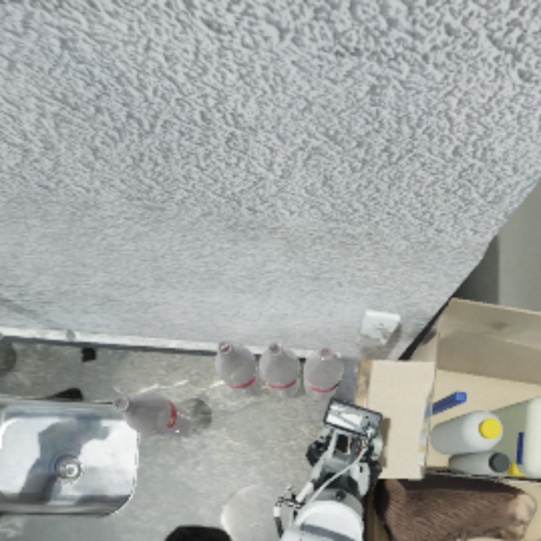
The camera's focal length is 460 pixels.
dist pixel [467, 517] to the steel sink near [45, 469] (centimeters): 107.5
farther of the steel sink near [45, 469] and the soda bottle near [141, 415]: steel sink
less depth (the white bottle near [459, 437] vs pixel [453, 226]): pixel [453, 226]
